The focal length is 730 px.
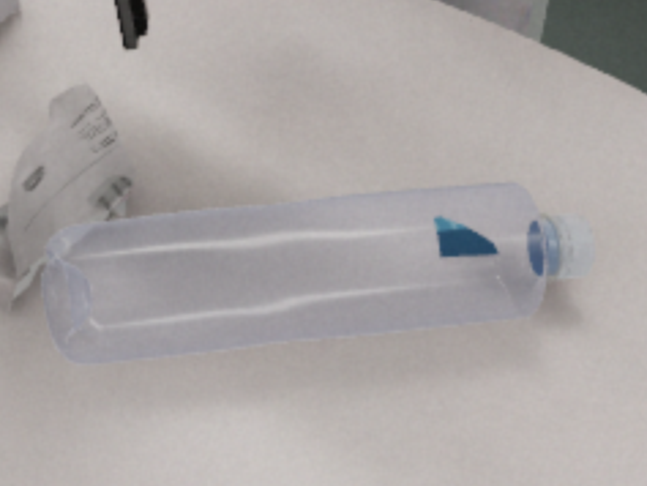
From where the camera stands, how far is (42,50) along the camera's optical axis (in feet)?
1.785

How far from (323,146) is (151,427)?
21.2 centimetres

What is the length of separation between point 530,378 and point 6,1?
0.530m

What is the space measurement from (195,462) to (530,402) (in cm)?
14.9

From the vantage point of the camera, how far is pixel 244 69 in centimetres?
50.8

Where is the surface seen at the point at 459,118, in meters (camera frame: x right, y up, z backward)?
(0.089, 0.081, -0.464)

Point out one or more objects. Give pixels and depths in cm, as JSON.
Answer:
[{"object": "clear plastic bottle", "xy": [318, 268], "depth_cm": 29.1}, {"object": "crumpled white wrapper", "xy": [83, 137], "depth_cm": 40.7}]

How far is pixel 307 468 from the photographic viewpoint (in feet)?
0.933

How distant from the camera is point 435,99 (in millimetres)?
480

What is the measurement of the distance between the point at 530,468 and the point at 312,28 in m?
0.385

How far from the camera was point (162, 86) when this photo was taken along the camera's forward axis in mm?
494

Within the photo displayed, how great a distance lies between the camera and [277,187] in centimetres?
41.2

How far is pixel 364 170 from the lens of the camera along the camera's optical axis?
16.65 inches

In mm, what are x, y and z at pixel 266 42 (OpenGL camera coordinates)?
(-41, 153, -537)

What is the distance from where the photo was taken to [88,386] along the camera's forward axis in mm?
312
